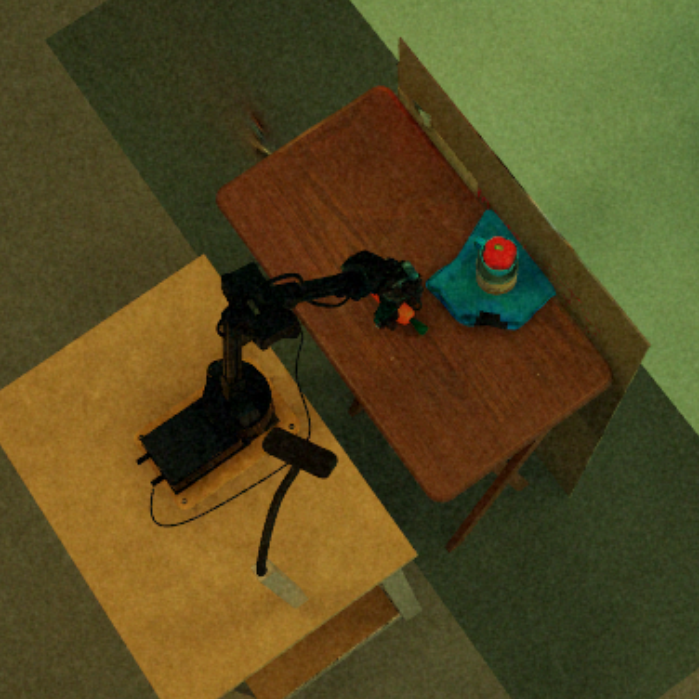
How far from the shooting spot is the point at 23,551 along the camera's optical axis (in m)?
2.82

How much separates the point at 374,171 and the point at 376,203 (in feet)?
0.18

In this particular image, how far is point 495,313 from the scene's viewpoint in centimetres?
210.2

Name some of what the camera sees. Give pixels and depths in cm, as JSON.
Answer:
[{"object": "blue folded cloth", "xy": [471, 303], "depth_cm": 211.4}]

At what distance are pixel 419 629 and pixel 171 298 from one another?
0.89m

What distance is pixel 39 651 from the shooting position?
108.61 inches

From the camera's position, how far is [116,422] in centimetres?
214.7

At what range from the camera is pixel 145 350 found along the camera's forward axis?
2176 mm

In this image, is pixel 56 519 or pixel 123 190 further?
pixel 123 190

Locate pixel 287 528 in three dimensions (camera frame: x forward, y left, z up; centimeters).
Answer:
(207.3, 9.1, -26.4)

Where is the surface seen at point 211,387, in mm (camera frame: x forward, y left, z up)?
(2048, 200, -55)

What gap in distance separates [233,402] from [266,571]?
1.061 ft

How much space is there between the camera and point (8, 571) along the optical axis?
2810 millimetres

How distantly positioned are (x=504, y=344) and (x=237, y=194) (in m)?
0.49

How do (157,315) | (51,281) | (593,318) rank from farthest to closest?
(51,281), (157,315), (593,318)

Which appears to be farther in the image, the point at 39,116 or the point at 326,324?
the point at 39,116

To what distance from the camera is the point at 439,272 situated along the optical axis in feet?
7.02

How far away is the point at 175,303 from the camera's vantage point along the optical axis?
7.193 feet
